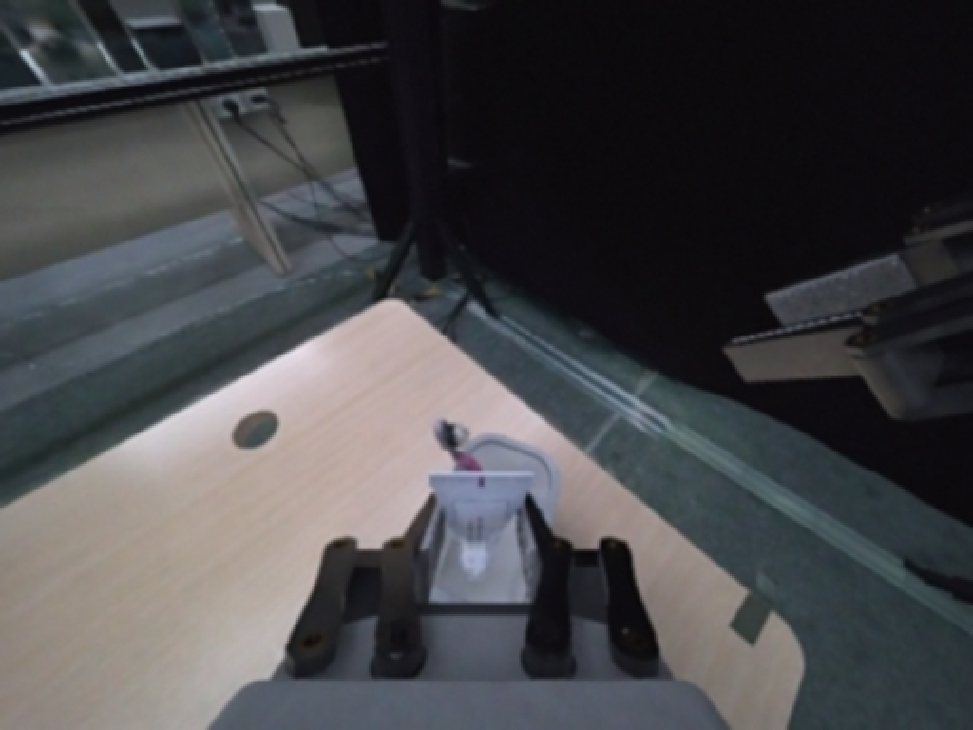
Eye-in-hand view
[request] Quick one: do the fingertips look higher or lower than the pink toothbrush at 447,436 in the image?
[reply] In the image, the fingertips appear lower than the pink toothbrush at 447,436.
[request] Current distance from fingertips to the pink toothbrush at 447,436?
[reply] I'd put it at 5.0 cm.
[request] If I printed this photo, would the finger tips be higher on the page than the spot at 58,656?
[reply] Yes.
